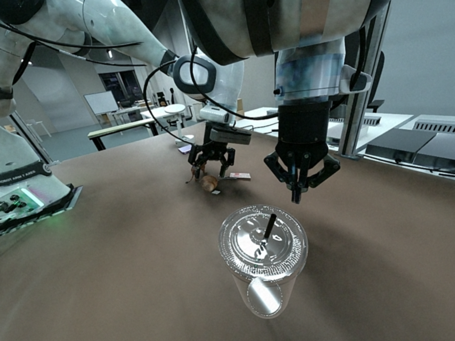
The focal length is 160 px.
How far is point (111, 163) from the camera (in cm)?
90.8
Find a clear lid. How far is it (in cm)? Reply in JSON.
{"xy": [259, 258], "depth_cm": 16.1}
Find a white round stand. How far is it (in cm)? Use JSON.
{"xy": [175, 109], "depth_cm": 90.0}
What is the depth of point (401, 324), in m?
0.206
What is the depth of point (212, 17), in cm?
13.9
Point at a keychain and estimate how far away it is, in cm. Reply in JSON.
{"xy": [207, 182], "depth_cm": 49.4}
